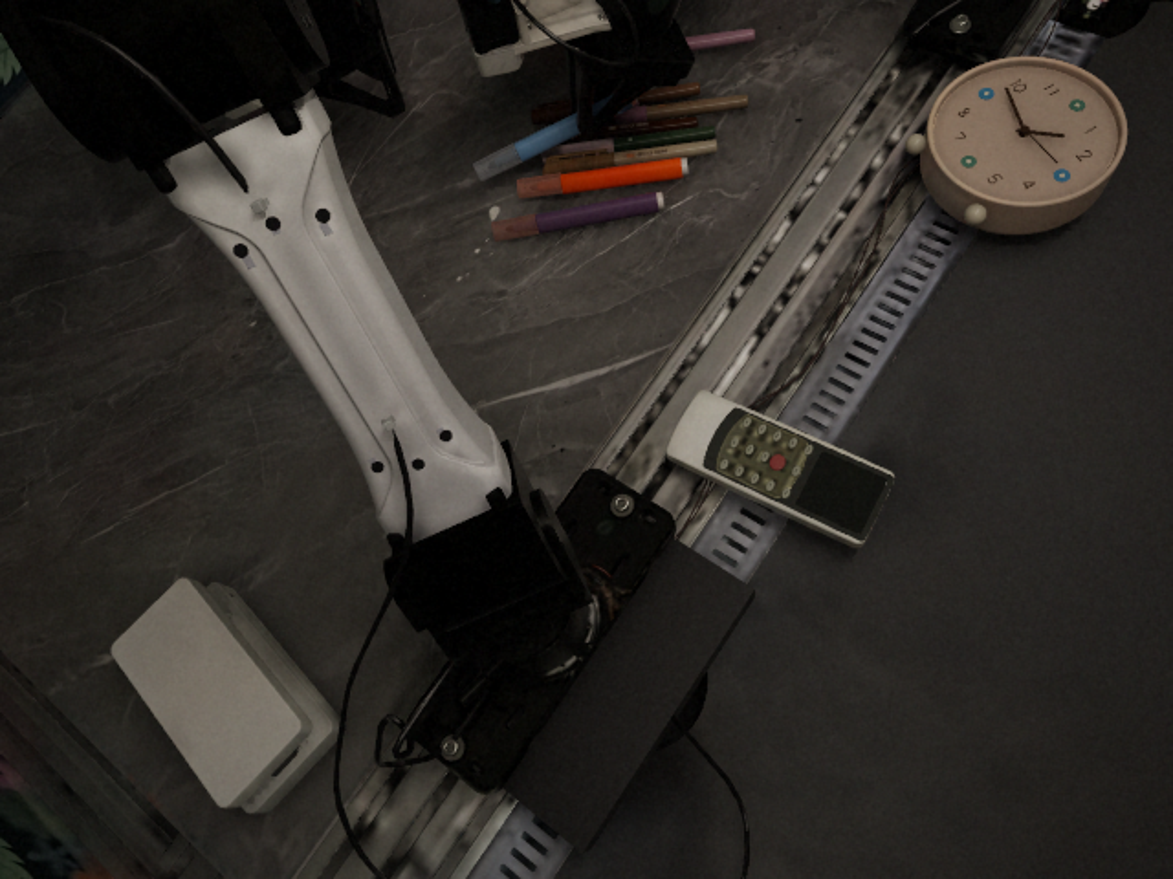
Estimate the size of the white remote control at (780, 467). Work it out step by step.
Physical span ≈ 13.7 cm
Endpoints: (680, 421), (879, 513)
Span in pixels = √((879 − 680)² + (513 − 421)²) = 219 px
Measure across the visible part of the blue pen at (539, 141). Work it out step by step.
Physical span ≈ 5.1 cm
Endpoints: (517, 153), (576, 123)
Span in pixels = √((576 − 517)² + (153 − 123)²) = 66 px
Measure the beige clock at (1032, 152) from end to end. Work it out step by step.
Physical span ≈ 12.6 cm
Endpoints: (944, 88), (1096, 199)
Span in pixels = √((1096 − 944)² + (199 − 88)²) = 188 px
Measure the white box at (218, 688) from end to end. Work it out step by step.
Physical span ≈ 14.9 cm
Endpoints: (150, 606), (296, 782)
Span in pixels = √((296 − 150)² + (782 − 606)²) = 229 px
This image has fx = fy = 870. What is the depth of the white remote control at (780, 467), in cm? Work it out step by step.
Depth = focal length × physical span / span in pixels = 870 × 13.7 / 219 = 54.4 cm
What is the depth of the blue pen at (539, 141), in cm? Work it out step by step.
Depth = focal length × physical span / span in pixels = 870 × 5.1 / 66 = 67.2 cm
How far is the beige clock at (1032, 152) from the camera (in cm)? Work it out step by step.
Depth = focal length × physical span / span in pixels = 870 × 12.6 / 188 = 58.3 cm
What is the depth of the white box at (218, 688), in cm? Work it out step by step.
Depth = focal length × physical span / span in pixels = 870 × 14.9 / 229 = 56.6 cm
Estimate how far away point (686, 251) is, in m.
0.650
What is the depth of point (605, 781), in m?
0.508
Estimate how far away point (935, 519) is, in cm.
55.0
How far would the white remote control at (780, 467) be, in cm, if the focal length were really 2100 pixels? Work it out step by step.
Depth = focal length × physical span / span in pixels = 2100 × 13.7 / 219 = 131.4 cm
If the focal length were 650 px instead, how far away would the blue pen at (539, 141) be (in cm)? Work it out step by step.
Depth = focal length × physical span / span in pixels = 650 × 5.1 / 66 = 50.2 cm
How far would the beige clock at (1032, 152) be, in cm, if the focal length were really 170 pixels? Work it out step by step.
Depth = focal length × physical span / span in pixels = 170 × 12.6 / 188 = 11.4 cm
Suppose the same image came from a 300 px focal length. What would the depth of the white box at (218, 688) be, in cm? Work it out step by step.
Depth = focal length × physical span / span in pixels = 300 × 14.9 / 229 = 19.5 cm
